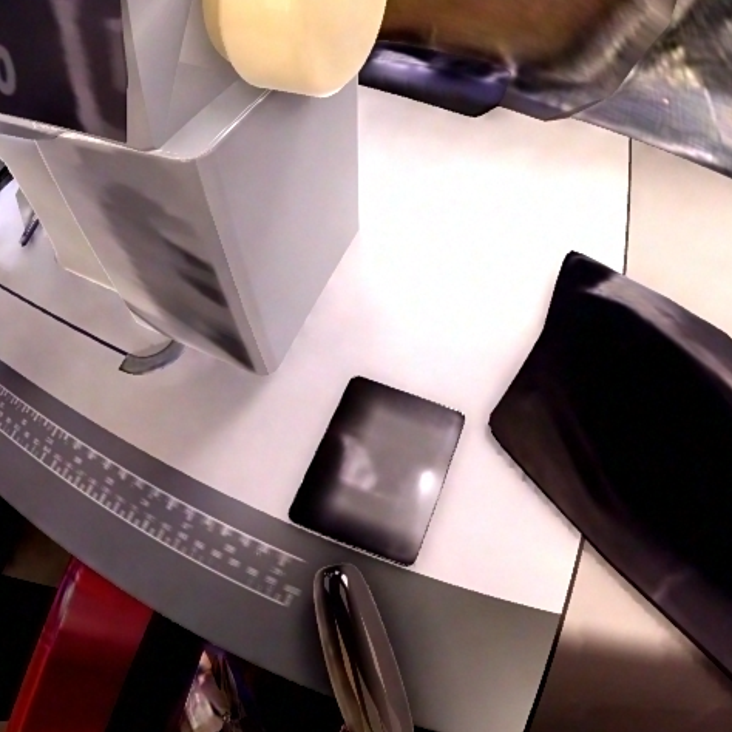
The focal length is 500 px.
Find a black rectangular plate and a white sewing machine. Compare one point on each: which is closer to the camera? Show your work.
Black rectangular plate: pixel (380, 496), depth: about 22.6 cm
White sewing machine: pixel (136, 136), depth: about 13.5 cm
Comparison: 13.5 < 22.6
Answer: white sewing machine
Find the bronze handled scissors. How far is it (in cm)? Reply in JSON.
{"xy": [235, 725], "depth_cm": 35.0}
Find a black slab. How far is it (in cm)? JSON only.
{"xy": [629, 399], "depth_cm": 24.0}
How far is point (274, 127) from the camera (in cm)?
17.4
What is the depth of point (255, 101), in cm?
15.9
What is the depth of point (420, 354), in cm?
27.5
